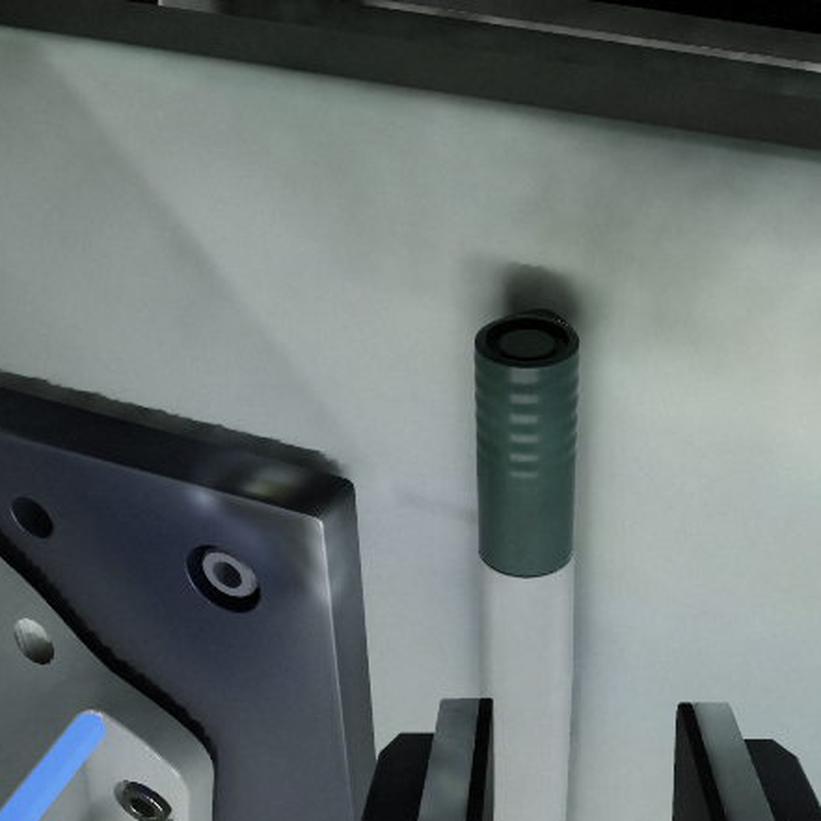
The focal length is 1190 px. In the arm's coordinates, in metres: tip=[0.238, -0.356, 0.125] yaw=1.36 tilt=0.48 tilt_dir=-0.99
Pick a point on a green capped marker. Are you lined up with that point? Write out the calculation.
Green capped marker: pixel (533, 753)
Going straight down, the gripper lands at: (710, 476)
Error right in the image ≈ -0.026 m
Error up in the image ≈ -0.061 m
Image right, in the arm's axes = (cos(yaw), sin(yaw)) = (cos(1.36), sin(1.36)) = (0.209, 0.978)
Image up, in the arm's axes = (-sin(yaw), cos(yaw)) = (-0.978, 0.209)
Move = error right × image right + error up × image up = -0.026 × (0.209, 0.978) + (-0.061) × (-0.978, 0.209) = (0.054, -0.038) m
Target = tip + move = (0.238, -0.356) + (0.054, -0.038) = (0.292, -0.394) m
Length of the move = √(0.054² + (-0.038)²) = 0.066 m
Lined up (within 0.02 m)? 0.066 ≥ 0.02, so no
